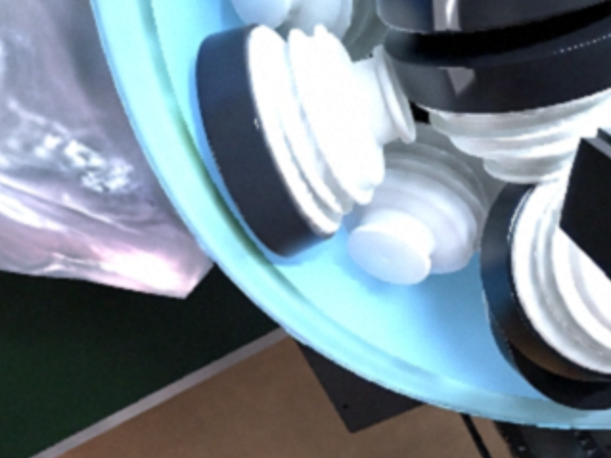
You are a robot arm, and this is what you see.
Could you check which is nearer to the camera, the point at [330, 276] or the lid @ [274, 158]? lid @ [274, 158]
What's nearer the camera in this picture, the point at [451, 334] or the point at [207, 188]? point at [207, 188]
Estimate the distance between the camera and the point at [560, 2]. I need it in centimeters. 15.1
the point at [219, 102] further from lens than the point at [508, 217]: No
